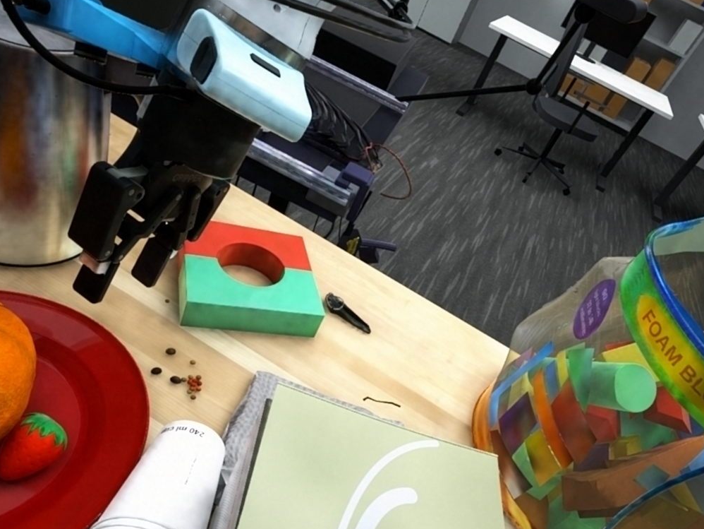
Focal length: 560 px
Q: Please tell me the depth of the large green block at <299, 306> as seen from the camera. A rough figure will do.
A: 61 centimetres
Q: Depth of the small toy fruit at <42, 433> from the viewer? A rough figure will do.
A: 39 centimetres
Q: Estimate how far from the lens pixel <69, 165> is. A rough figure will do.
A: 52 centimetres
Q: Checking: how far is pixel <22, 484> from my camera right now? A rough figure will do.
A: 40 centimetres
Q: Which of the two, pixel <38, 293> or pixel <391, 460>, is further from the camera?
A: Pixel <38, 293>
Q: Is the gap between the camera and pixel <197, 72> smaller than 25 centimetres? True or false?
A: False
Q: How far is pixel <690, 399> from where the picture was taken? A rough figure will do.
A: 37 centimetres
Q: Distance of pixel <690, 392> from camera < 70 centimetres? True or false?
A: True
